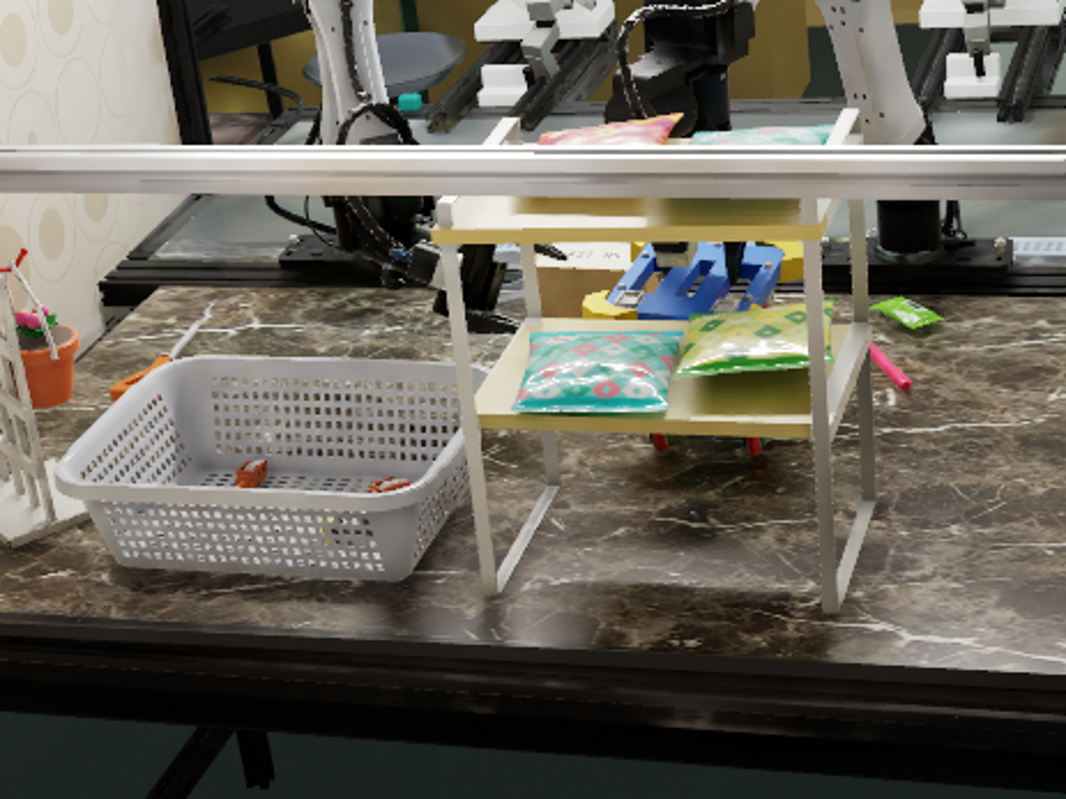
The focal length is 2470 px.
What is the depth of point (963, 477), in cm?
215.7
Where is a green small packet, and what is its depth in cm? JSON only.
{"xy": [894, 307], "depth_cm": 246.9}
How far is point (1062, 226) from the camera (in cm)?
263.2
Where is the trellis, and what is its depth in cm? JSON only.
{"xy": [24, 503], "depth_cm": 232.1}
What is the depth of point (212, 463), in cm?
234.6
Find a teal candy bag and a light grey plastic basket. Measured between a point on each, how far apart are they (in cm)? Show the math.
Teal candy bag: pixel (569, 367), depth ≈ 201.0 cm
Light grey plastic basket: pixel (404, 512), depth ≈ 205.4 cm
Offset across the image ≈ 18.2 cm
Depth offset = 205.4 − 201.0 = 4.4 cm
Distance = √(offset across the image² + depth offset²) = √(18.2² + 4.4²) = 18.7 cm
